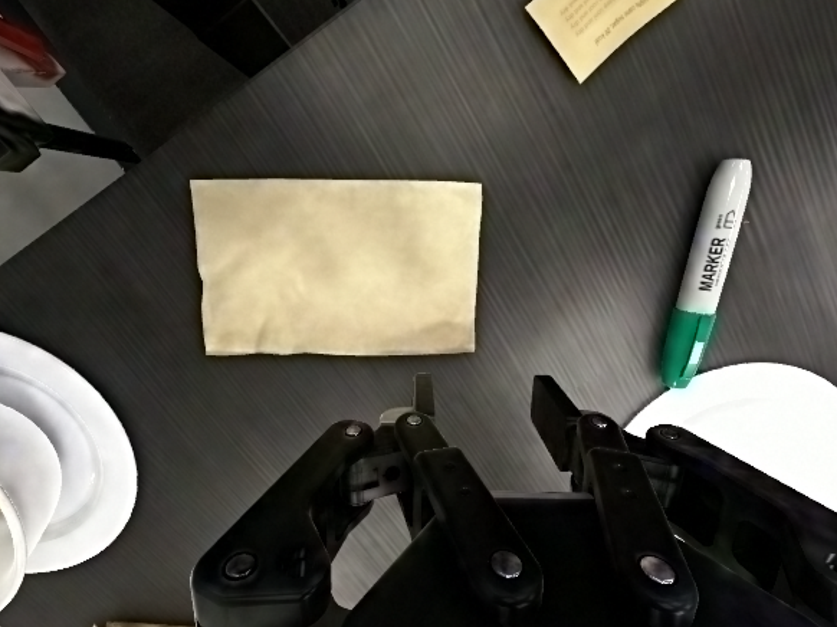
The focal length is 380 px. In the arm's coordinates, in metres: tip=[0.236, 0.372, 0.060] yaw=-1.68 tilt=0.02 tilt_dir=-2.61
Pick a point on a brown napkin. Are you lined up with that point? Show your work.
Brown napkin: pixel (410, 269)
Going straight down, the gripper lands at: (458, 337)
Gap right in the picture ≈ -0.030 m
Gap up in the picture ≈ 0.041 m
Picture right, in the arm's axes = (cos(yaw), sin(yaw)) = (cos(-1.68), sin(-1.68)) = (-0.109, -0.994)
Picture up, in the arm's axes = (-sin(yaw), cos(yaw)) = (0.994, -0.109)
Move = gap right × picture right + gap up × picture up = -0.030 × (-0.109, -0.994) + 0.041 × (0.994, -0.109) = (0.044, 0.025) m
New position = tip + move = (0.236, 0.372) + (0.044, 0.025) = (0.280, 0.397) m
Length of the move = √(0.044² + 0.025²) = 0.051 m
Lined up (within 0.02 m)? 0.051 ≥ 0.02, so no
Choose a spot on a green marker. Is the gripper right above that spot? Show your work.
Green marker: pixel (693, 294)
Going straight down, the gripper lands at: (458, 337)
Gap right in the picture ≈ 0.135 m
Gap up in the picture ≈ 0.031 m
Picture right, in the arm's axes = (cos(yaw), sin(yaw)) = (cos(-1.68), sin(-1.68)) = (-0.109, -0.994)
Picture up, in the arm's axes = (-sin(yaw), cos(yaw)) = (0.994, -0.109)
Move = gap right × picture right + gap up × picture up = 0.135 × (-0.109, -0.994) + 0.031 × (0.994, -0.109) = (0.016, -0.138) m
New position = tip + move = (0.236, 0.372) + (0.016, -0.138) = (0.252, 0.234) m
Length of the move = √(0.016² + (-0.138)²) = 0.139 m
Lined up (within 0.02 m)? 0.139 ≥ 0.02, so no
